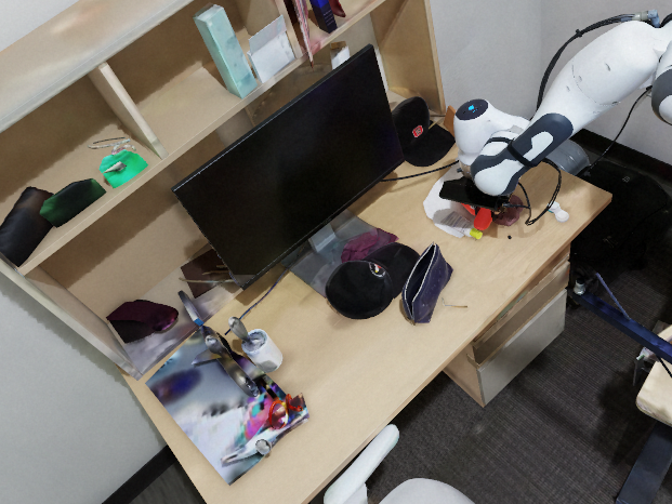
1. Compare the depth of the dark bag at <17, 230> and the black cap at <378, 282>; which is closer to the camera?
the dark bag
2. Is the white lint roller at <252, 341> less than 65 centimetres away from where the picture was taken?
no
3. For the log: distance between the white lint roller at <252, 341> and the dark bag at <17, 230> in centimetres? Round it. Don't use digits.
fifty-four centimetres
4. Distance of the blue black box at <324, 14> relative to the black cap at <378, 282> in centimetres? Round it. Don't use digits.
sixty-four centimetres
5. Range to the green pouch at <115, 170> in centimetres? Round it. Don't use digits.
one hundred twenty centimetres
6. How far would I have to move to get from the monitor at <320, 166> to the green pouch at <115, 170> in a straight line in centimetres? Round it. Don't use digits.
forty-five centimetres
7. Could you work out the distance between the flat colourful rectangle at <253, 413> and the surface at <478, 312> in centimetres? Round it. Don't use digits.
fifty-eight centimetres
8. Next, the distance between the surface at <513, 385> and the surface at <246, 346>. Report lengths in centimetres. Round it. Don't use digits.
one hundred ten centimetres
